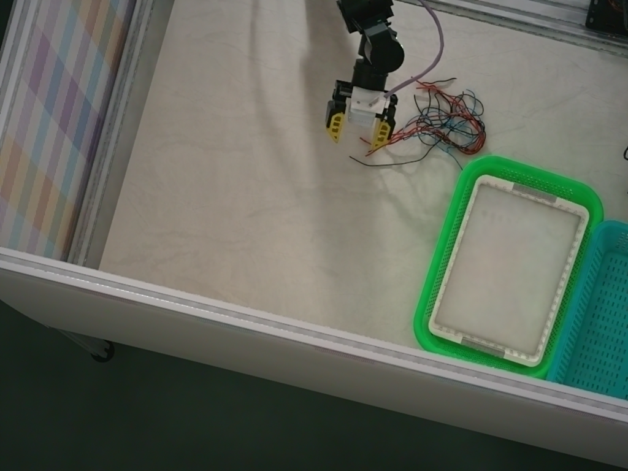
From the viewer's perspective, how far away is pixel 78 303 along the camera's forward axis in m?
3.591

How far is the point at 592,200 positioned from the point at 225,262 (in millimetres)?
671

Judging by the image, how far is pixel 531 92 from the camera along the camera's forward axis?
4.307 metres

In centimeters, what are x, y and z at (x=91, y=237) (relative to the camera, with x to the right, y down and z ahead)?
(-41.2, 0.4, 436.4)

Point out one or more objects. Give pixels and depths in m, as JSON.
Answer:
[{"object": "teal plastic basket", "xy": [575, 313], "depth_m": 4.152}, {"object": "white plastic basket", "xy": [527, 245], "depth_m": 4.229}]

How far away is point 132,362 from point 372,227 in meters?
0.937

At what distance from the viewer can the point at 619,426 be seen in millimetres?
3330

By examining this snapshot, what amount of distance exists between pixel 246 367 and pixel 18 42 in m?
0.877

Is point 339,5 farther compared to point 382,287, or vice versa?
point 382,287

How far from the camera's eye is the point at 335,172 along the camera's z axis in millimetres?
4299

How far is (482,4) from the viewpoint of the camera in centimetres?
434.2

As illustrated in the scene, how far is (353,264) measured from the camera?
427.4cm

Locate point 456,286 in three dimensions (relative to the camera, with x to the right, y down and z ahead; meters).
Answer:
(0.256, 0.091, 4.237)

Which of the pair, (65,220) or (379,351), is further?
(65,220)

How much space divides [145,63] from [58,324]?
1.824ft

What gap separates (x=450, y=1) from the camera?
4336 millimetres

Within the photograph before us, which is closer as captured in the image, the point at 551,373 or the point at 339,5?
the point at 339,5

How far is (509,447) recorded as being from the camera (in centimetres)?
497.7
